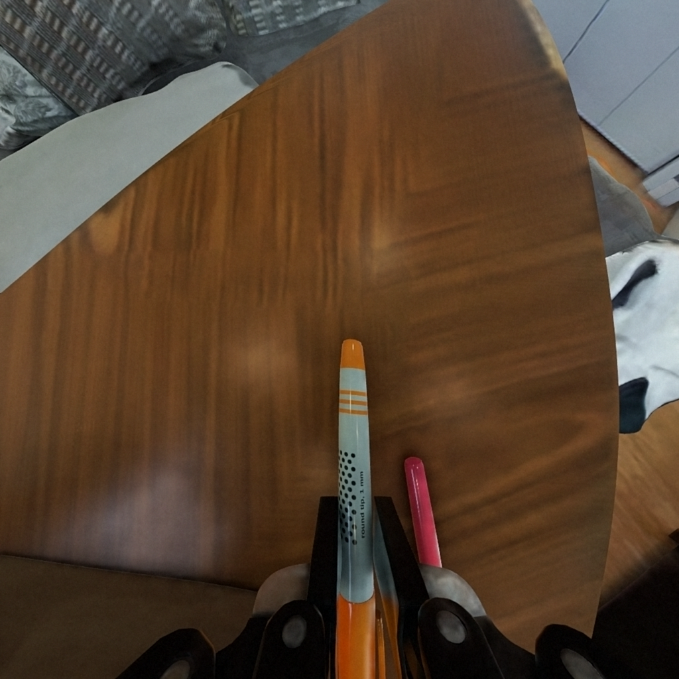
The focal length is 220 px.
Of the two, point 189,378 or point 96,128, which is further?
point 96,128

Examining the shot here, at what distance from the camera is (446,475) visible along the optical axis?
110mm

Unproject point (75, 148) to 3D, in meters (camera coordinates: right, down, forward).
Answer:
(-0.487, -0.353, 0.397)

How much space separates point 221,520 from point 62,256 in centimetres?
17.7

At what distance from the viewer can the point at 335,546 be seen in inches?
2.39

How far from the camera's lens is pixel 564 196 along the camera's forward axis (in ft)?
0.417

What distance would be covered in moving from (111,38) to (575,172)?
104.1 cm

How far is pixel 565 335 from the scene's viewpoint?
118mm

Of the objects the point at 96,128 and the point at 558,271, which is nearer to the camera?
the point at 558,271

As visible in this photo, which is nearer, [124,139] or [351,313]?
[351,313]

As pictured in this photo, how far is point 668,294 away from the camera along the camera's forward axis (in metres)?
0.515

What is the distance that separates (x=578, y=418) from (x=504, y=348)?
51 mm

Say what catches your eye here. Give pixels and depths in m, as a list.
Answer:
- pink marker [413, 479]: 0.102 m

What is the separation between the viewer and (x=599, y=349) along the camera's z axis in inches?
4.58

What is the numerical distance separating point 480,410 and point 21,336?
0.848 feet

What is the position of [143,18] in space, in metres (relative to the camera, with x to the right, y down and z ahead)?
(-0.485, -0.793, 0.532)

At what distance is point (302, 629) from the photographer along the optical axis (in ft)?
0.131

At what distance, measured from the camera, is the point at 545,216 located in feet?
0.413
